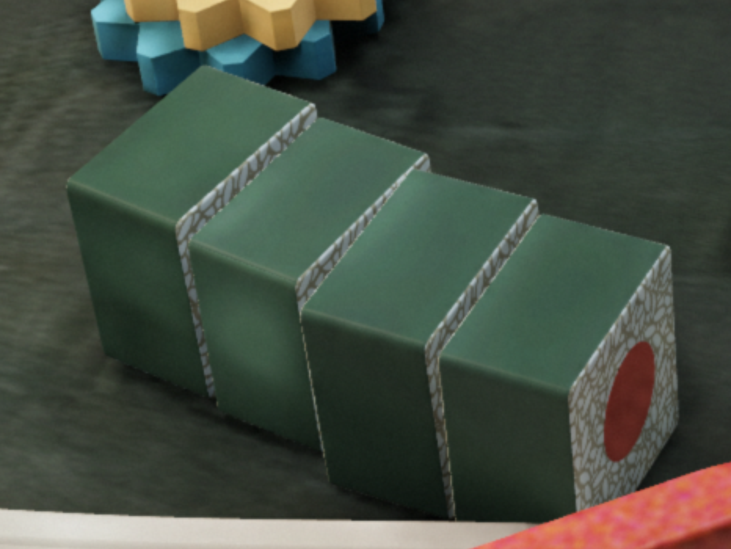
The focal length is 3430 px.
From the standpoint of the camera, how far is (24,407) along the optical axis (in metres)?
0.545

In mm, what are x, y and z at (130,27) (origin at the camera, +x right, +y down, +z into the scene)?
(-42, -44, 608)

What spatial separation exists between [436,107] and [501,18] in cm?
2.7

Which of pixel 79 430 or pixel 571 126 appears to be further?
pixel 571 126

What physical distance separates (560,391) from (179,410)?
84mm

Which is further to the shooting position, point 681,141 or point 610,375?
point 681,141

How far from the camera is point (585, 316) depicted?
490 millimetres

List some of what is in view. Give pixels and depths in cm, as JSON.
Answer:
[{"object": "dark green block", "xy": [526, 446], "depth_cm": 48.9}]

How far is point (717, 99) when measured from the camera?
586mm

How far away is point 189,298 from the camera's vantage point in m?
0.526

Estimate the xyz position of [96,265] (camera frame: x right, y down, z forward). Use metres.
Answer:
(-0.042, -0.001, 0.536)

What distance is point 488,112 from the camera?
0.590 metres

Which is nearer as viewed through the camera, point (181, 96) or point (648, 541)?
point (648, 541)

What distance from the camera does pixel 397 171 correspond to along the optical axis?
522 mm

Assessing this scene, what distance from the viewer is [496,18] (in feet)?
2.006

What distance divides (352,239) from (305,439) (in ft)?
0.113

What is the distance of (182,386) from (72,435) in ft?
0.062

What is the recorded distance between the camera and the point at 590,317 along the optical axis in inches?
19.28
